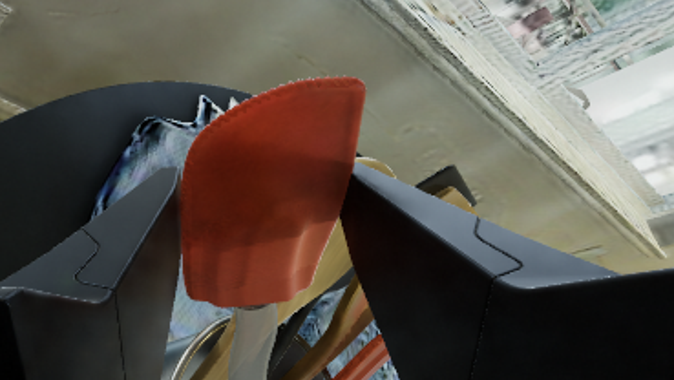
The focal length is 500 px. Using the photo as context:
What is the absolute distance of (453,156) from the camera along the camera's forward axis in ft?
4.484

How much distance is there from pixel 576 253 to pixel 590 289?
200.7cm

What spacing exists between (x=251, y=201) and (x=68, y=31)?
98.3cm

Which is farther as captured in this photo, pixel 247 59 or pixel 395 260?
pixel 247 59

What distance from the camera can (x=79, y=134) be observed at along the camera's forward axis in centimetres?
41.1

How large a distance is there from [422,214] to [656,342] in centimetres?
3.8

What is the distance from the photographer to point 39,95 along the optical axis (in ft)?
3.349

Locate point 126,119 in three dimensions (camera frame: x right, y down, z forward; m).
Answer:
(-0.208, -0.069, 0.461)

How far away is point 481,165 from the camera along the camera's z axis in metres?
1.413

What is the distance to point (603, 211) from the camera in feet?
5.389

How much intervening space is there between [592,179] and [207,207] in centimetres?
160.6

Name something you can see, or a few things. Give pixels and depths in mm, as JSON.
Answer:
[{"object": "red orange spatula", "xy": [251, 189], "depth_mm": 94}]

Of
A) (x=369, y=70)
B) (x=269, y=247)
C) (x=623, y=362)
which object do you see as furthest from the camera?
(x=369, y=70)

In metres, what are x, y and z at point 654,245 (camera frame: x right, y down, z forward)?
(0.931, 0.146, 1.847)

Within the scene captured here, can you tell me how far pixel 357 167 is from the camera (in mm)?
107

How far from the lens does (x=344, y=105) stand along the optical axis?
8.7 cm

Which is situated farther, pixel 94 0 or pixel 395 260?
pixel 94 0

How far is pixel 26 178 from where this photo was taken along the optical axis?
358mm
